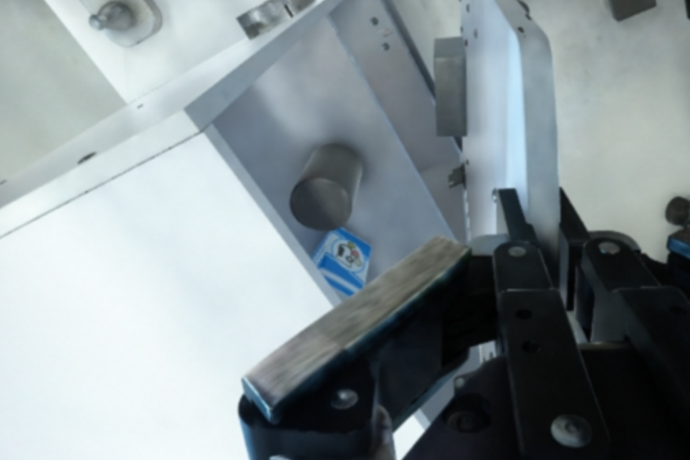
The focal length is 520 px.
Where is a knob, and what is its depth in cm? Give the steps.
Position in the image: (109, 15)
Endpoints: (91, 15), (131, 15)
Size in pixels = 131 - 91 = 40 px
Real size ≈ 3.8 cm
Depth = focal length × real size / size in pixels = 520 × 3.8 / 40 = 49.4 cm
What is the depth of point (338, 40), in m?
0.373
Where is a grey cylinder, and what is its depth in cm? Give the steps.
Position in the image: (311, 204)
Endpoints: (301, 174), (354, 200)
Size in pixels = √((354 - 301)² + (200 - 174)²) = 59 px
Real size ≈ 4.2 cm
Depth = focal length × real size / size in pixels = 520 × 4.2 / 59 = 37.0 cm
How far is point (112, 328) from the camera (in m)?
0.216
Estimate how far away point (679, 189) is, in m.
1.097
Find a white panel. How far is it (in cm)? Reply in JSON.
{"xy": [505, 127], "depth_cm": 18.9}
